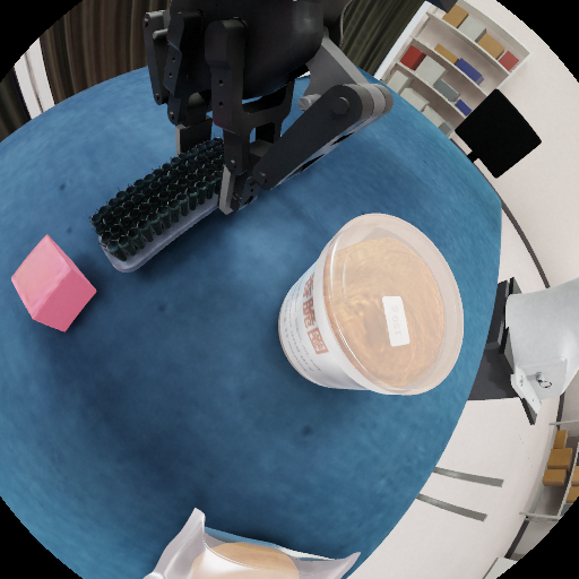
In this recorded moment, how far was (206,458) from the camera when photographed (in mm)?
113

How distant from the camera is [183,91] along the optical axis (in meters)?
0.080

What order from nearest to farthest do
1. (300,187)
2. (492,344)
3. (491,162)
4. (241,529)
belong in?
(241,529) < (300,187) < (492,344) < (491,162)

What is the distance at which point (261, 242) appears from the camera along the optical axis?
17.0cm

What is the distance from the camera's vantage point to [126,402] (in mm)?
109

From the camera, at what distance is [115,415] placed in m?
0.104

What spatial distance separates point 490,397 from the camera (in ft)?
0.958

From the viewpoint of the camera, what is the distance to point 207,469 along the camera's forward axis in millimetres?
110

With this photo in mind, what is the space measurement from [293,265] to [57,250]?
0.153 metres

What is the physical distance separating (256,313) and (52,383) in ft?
0.480

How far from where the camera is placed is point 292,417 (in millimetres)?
137

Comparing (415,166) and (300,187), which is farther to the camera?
(415,166)

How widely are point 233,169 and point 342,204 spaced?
0.135m

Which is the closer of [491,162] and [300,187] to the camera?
[300,187]

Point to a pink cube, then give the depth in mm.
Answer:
(44, 275), 83 mm

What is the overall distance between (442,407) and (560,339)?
20.6cm

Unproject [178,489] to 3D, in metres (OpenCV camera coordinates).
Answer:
(-0.066, 0.118, 0.100)

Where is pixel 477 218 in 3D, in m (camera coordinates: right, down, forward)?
(0.318, -0.119, 0.317)
